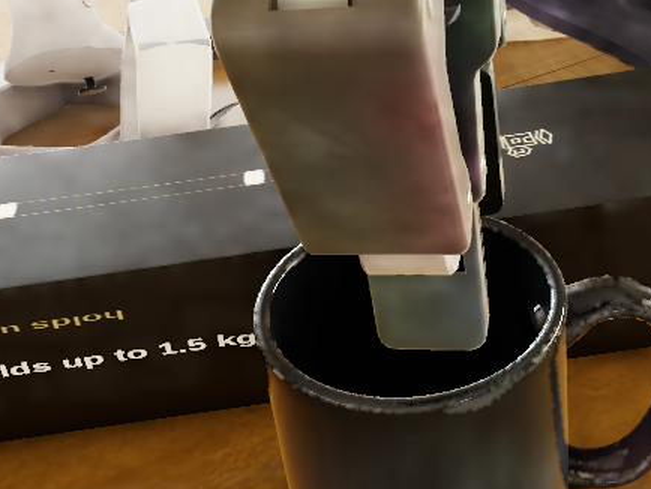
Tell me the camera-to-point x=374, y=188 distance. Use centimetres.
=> 17.2 cm
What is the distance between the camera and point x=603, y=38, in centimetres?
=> 52.2 cm
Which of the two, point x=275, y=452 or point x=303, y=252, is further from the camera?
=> Point x=275, y=452
